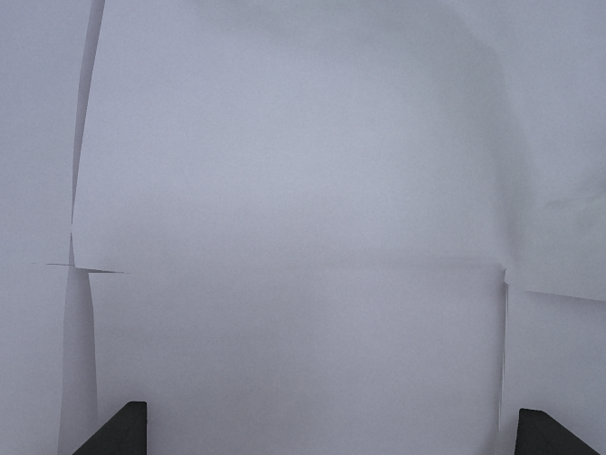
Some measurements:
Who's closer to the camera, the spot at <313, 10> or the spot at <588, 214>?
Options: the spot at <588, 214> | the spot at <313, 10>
the spot at <588, 214>
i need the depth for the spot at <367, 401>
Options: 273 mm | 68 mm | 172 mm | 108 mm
108 mm
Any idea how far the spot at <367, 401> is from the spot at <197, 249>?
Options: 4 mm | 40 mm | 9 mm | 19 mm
40 mm
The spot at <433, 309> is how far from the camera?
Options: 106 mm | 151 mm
106 mm
